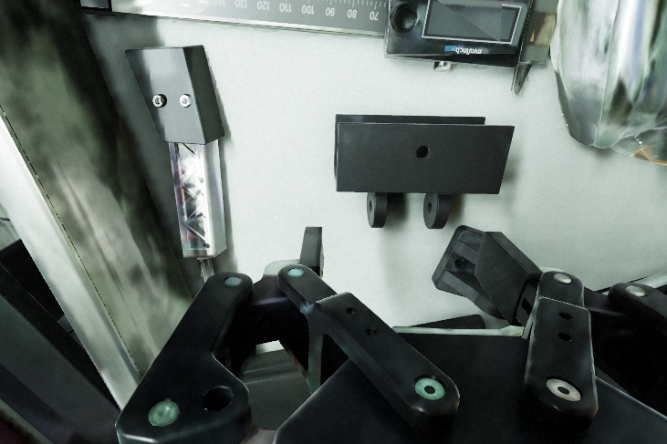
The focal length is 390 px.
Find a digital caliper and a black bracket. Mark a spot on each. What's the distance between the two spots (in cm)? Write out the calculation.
Digital caliper: pixel (418, 22), depth ≈ 16.7 cm
Black bracket: pixel (414, 158), depth ≈ 17.2 cm
Difference in the image plane ≈ 5.7 cm
Depth difference = 17.2 - 16.7 = 0.5 cm
Total distance = sqrt(difference in the image plane^2 + depth difference^2) = sqrt(5.7^2 + 0.5^2) = 5.7 cm
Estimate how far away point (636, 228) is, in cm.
22.3
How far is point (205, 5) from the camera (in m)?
0.17
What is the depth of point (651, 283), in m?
0.21
